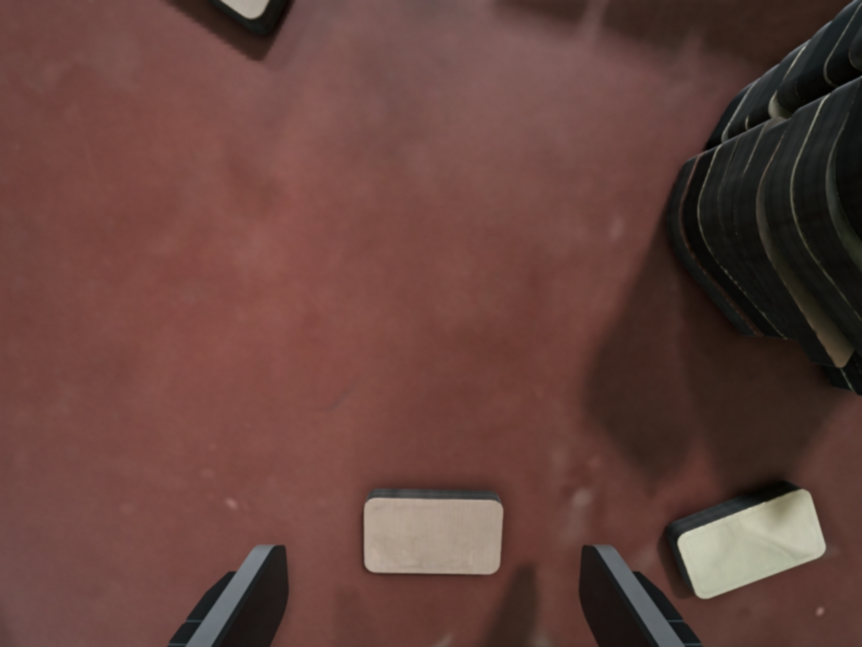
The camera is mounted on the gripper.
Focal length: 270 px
Give me the side offset to the surface at x=536, y=356, measured from the fingertips.
right 0.035 m
Give me the side offset to the surface at x=42, y=325, measured from the fingertips.
left 0.130 m
Give me the side offset to the surface at x=707, y=359, measured from the fingertips.
right 0.093 m
Determine, in the wrist camera frame, whether the TCP must shift up or down to point straight at the surface at x=42, y=325.
up
Looking down the gripper's axis, how far ahead of the tips is the surface at x=42, y=325?
0.014 m
